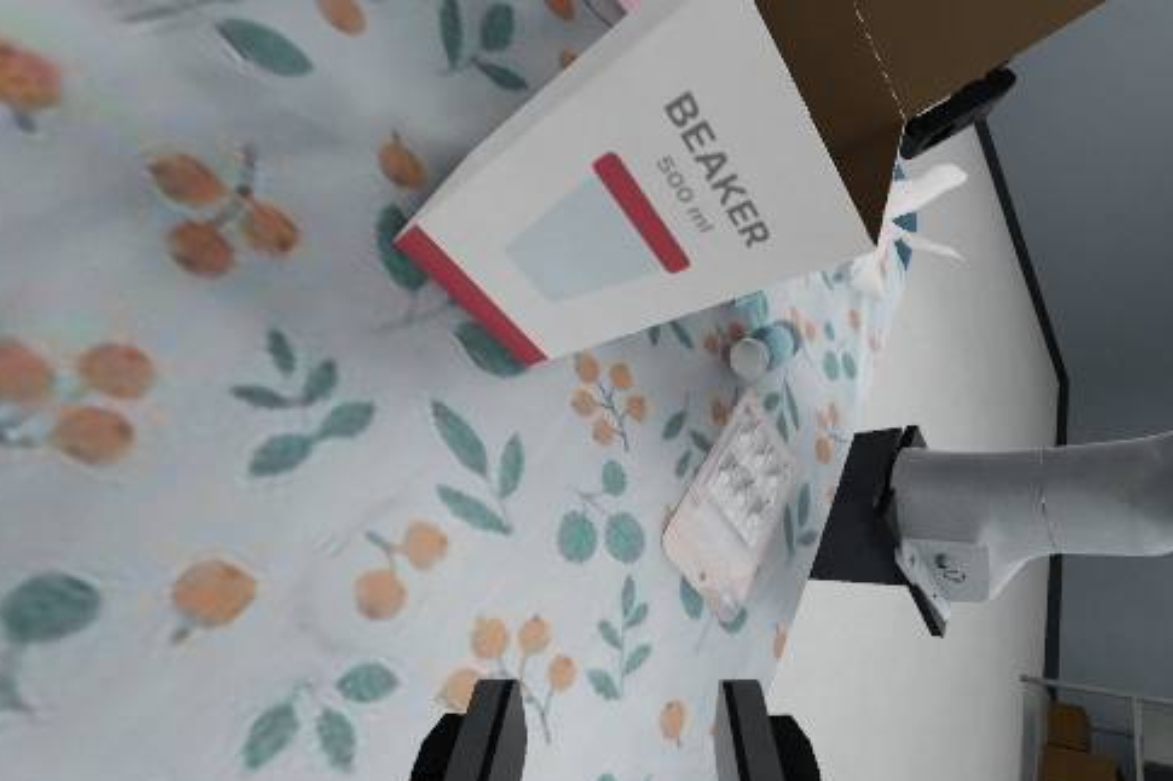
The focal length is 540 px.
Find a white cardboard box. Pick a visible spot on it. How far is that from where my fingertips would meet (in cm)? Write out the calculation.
Where the fingertips would meet: at (618, 738), depth ≈ 9.8 cm
White cardboard box: at (586, 189), depth ≈ 20.5 cm
Forward = object depth - fingertip depth = 20.5 - 9.8 = 10.7 cm
Right of the fingertips ≈ -1.7 cm
Down from the fingertips ≈ -14.7 cm
Straight-line distance = √(forward² + right² + down²) = √(10.7² + (-1.7)² + (-14.7)²) = 18.3 cm
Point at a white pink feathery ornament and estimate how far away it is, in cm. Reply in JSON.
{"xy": [954, 175], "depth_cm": 57.7}
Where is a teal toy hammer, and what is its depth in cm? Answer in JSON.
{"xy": [782, 337], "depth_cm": 44.4}
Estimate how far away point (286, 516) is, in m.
0.228
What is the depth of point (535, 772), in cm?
29.0
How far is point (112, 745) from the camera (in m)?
0.185
